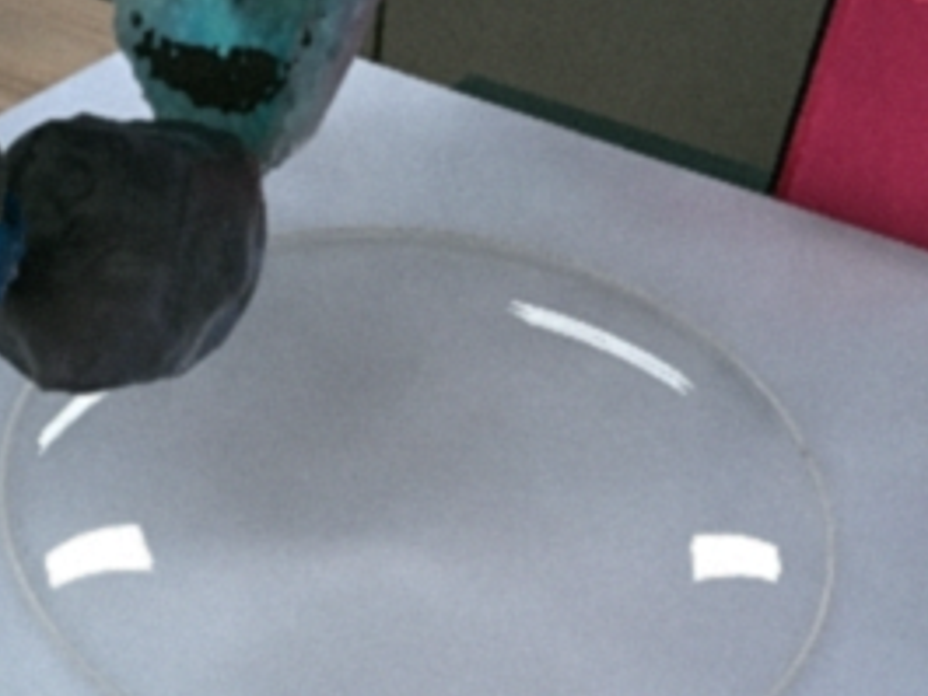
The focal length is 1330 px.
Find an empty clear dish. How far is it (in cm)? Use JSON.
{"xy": [544, 592], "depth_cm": 13.5}
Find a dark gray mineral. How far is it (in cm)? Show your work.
Position in the image: (155, 204)
Endpoints: (98, 394), (151, 119)
Apparent span = √((151 - 98)² + (394 - 119)²) = 280 px
Physical span ≈ 2.6 cm
Distance = focal length · physical span / apparent span = 1330 · 2.6 / 280 = 12.3 cm
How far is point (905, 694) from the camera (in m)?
0.136
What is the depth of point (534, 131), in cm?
22.2
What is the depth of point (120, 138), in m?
0.115
